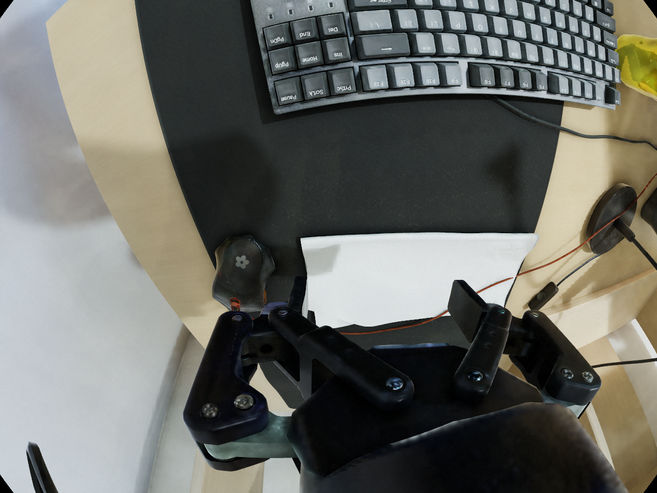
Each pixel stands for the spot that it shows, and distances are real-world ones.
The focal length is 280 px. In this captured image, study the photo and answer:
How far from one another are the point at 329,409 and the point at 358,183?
0.695ft

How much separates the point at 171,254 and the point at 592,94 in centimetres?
49.7

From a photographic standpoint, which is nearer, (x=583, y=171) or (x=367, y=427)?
(x=367, y=427)

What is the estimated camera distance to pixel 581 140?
0.21 metres

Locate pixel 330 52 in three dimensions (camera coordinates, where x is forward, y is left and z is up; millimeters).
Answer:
(151, -1, 128)

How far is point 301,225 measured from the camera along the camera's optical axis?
27.7cm

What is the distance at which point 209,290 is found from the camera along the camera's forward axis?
340 millimetres

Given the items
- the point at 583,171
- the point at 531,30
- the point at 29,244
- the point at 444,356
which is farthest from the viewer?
the point at 29,244

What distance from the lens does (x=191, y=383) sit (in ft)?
2.29

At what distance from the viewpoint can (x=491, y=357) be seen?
75 mm

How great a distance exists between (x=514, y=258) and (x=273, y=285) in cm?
31.0

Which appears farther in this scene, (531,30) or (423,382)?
(531,30)

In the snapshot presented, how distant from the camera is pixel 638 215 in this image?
26.3 cm

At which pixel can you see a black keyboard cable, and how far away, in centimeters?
(559, 128), 19.8 centimeters

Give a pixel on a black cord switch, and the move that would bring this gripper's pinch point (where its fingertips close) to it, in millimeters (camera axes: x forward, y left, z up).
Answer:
(551, 293), offset (166, -324, -52)

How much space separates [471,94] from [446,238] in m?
0.15

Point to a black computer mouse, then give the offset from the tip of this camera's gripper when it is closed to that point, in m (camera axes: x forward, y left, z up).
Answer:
[240, 276], offset (0.101, 0.121, -0.007)

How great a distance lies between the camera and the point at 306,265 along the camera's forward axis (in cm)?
30.1

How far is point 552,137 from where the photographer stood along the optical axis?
209 mm

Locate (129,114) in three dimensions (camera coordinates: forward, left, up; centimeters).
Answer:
(19.8, 19.4, 12.9)
